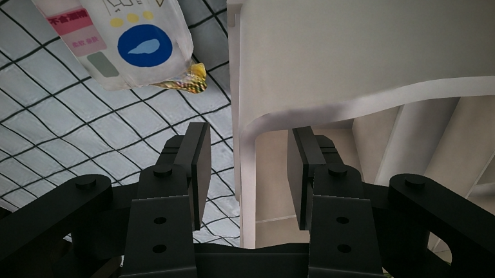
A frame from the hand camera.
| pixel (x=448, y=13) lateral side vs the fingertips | Right |
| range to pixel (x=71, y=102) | 44.9 cm |
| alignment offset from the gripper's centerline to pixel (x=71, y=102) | 18.1 cm left, 7.5 cm down |
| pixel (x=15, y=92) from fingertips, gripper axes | 23.2 cm left, 6.2 cm down, 28.1 cm forward |
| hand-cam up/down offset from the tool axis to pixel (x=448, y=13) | 4.6 cm up |
